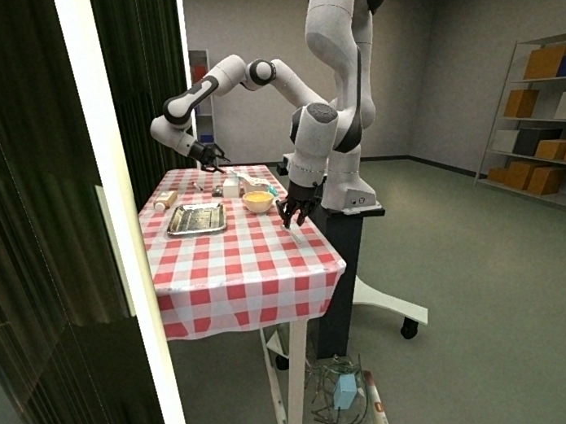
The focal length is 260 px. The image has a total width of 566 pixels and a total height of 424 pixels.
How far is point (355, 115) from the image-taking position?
64.4 centimetres

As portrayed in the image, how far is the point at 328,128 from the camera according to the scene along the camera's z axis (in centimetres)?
55.1

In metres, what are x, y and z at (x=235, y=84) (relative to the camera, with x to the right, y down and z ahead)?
(-0.207, -0.558, 1.146)

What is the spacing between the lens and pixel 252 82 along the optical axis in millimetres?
1149

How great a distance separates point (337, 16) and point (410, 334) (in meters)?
1.377

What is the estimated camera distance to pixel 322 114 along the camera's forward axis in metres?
0.547

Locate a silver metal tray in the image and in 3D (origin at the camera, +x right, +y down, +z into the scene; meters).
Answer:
(207, 221), at (-0.260, 0.034, 0.902)

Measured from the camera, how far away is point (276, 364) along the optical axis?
45.32 inches

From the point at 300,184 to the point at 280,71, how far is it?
79.1 cm

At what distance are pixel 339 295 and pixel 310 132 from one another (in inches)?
30.03

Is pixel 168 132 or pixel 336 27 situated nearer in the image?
pixel 336 27

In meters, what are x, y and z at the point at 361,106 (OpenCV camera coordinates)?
(0.230, -0.308, 0.765)

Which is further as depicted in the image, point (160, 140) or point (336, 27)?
point (160, 140)

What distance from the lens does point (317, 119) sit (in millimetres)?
545

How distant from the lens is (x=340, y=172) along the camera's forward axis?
914 millimetres

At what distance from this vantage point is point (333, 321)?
1144 millimetres

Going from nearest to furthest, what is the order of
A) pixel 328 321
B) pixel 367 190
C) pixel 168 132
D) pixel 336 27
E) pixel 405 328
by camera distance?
pixel 336 27 < pixel 367 190 < pixel 168 132 < pixel 328 321 < pixel 405 328

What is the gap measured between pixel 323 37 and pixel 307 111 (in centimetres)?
20.7
